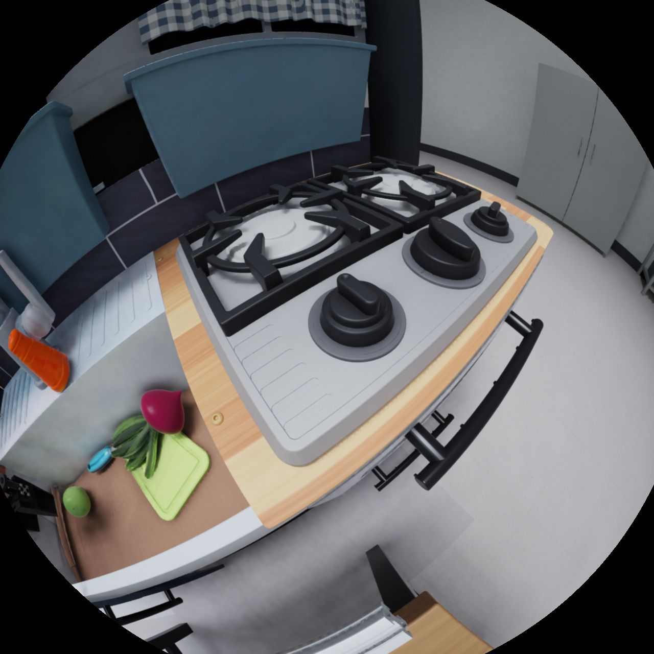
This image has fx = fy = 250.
**is the spot at (212, 226) further away than 11 in from cam**
No.

**How far does the knob at pixel (436, 252) sit from the orange carrot at pixel (49, 360), in inches?**
Approx. 11.5 in.

**Which one is more in the foreground, the beet at pixel (164, 409) or the knob at pixel (436, 252)?**
The knob.

**Of the two, the orange carrot at pixel (49, 360) and the spot at (196, 574), which is closest to the camera?**
The orange carrot at pixel (49, 360).

**Find the distance between the tap lever at pixel (46, 314) and the camera. Give it in inches.**
Approx. 4.5 in.

**In this image, is the spot at (139, 286) over 20 in away from the camera?**
No.

**Please report the distance between the lens and the spot at (475, 291). Give it in inches.**
Approx. 5.1 in.

**What is the Euclidean distance between the tap lever at pixel (46, 314) and the beet at pixel (164, 409), in inches?**
Approx. 5.6 in.

